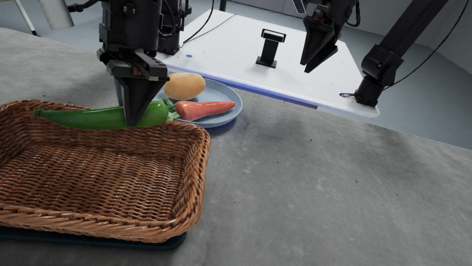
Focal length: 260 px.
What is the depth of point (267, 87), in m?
0.720
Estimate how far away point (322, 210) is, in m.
0.401
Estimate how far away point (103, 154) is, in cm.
37.9
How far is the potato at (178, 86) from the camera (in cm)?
54.5
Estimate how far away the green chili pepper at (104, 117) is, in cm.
32.2
